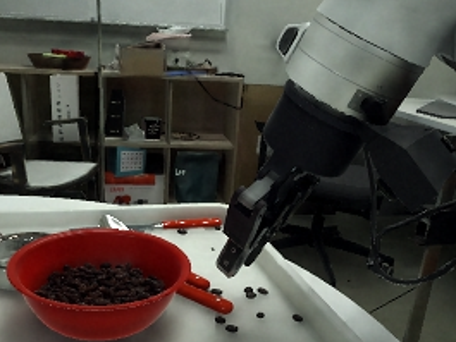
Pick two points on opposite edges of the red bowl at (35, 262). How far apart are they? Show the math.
Actual size ≈ 14.0 cm
Edge pixels: (12, 284), (183, 284)
Size in pixels = 183 − 12 = 171 px
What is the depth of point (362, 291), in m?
2.07
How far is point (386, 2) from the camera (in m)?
0.31
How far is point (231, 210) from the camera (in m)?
0.38
